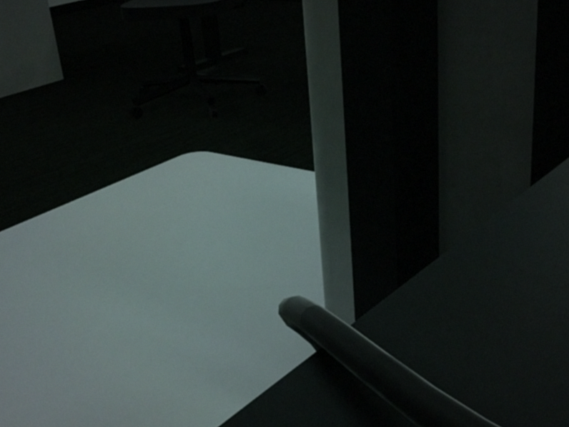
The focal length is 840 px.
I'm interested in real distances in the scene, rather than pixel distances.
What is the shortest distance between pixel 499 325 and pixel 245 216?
1.800 feet

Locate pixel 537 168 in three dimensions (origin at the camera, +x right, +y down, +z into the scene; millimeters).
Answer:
(102, -18, 337)

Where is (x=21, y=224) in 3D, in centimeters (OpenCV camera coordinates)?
(-23.6, 1.0, 75.8)

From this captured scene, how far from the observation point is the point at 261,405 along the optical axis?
0.547 feet

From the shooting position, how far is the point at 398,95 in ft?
1.100

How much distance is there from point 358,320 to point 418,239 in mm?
184

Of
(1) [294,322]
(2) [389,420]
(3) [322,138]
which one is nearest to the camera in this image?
(2) [389,420]

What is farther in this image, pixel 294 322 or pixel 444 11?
pixel 444 11

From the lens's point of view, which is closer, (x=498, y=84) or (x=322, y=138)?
(x=498, y=84)

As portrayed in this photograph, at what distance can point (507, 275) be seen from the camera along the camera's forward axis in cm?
20.7

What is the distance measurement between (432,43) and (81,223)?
47.4 cm

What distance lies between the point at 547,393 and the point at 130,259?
53.5 cm

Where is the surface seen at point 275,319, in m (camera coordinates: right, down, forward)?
(-0.006, 0.070, 0.558)

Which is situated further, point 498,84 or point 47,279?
point 47,279

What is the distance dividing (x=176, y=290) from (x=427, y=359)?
1.474ft

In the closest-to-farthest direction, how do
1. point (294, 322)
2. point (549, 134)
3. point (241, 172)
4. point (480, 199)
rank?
1. point (294, 322)
2. point (549, 134)
3. point (480, 199)
4. point (241, 172)

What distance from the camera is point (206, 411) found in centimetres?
47.0

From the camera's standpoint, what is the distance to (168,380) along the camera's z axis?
50.3cm

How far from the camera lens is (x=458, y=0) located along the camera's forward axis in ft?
1.110

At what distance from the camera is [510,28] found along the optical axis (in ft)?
1.077

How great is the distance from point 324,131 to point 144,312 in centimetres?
23.8

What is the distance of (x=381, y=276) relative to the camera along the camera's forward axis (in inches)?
14.53

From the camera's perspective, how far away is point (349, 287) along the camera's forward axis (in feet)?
1.428
